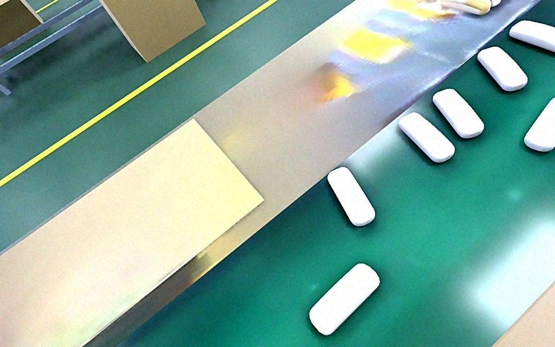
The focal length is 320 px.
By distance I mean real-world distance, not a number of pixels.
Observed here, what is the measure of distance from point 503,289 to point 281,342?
26.8 centimetres

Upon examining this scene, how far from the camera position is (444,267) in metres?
0.398

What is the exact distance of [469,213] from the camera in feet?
1.400

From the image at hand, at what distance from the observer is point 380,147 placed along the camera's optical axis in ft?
1.718

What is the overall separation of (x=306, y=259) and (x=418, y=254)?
5.76 inches

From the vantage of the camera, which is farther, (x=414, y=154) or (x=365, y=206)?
(x=414, y=154)

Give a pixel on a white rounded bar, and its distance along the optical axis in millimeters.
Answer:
(351, 194), 464 millimeters

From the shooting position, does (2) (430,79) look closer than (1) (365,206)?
No

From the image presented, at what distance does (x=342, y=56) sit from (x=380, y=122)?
0.206 m

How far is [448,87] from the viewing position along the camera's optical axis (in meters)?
0.554

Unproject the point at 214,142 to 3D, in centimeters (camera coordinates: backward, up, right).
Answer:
(-63.4, 6.1, -12.3)

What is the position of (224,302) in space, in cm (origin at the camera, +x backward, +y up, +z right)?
(-44.9, -18.0, -7.4)

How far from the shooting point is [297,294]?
0.428 m

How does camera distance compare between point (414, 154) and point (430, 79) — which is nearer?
point (414, 154)

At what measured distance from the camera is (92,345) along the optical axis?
0.465 metres

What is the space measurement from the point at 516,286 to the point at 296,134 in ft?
1.248

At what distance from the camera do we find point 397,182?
0.480 meters

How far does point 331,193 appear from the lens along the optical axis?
1.640ft
